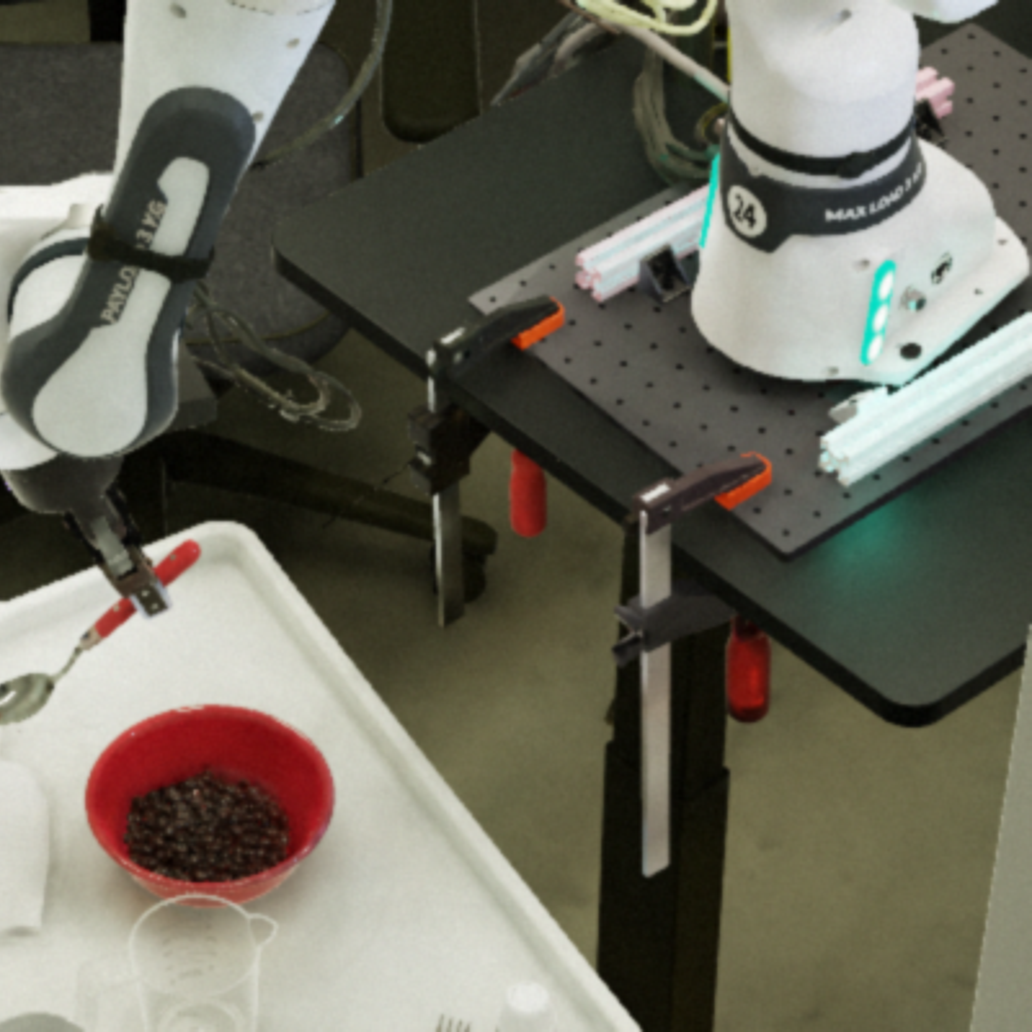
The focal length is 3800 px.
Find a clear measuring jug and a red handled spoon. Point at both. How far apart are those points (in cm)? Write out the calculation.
Clear measuring jug: at (176, 971), depth ≈ 240.8 cm
Red handled spoon: at (14, 700), depth ≈ 245.1 cm
Difference in the image plane ≈ 20.0 cm
Depth difference = 245.1 - 240.8 = 4.3 cm
Total distance = sqrt(difference in the image plane^2 + depth difference^2) = sqrt(20.0^2 + 4.3^2) = 20.5 cm
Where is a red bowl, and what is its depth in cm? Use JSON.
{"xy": [130, 775], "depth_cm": 252.0}
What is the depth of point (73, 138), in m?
3.51
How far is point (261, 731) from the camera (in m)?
2.52
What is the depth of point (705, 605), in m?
2.38
